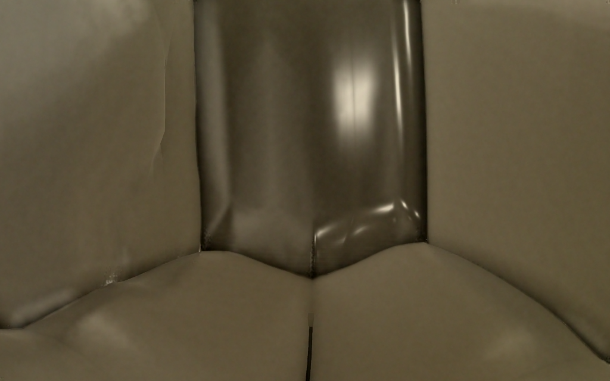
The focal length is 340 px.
Estimate the distance that separates the surface at (452, 290) and the surface at (387, 25). A rough figure will do.
Answer:
5 inches or so.
Estimate the distance that separates the surface at (286, 126) and the surface at (372, 9). A rough figure will do.
Answer:
3 inches or so.
Estimate the distance that separates the surface at (106, 230) and the surface at (423, 103). A rough figure will do.
Answer:
5 inches or so.
what is distance of the surface at (372, 9) to the camera
A rough figure will do.
Answer:
It's roughly 6 inches from the lens.
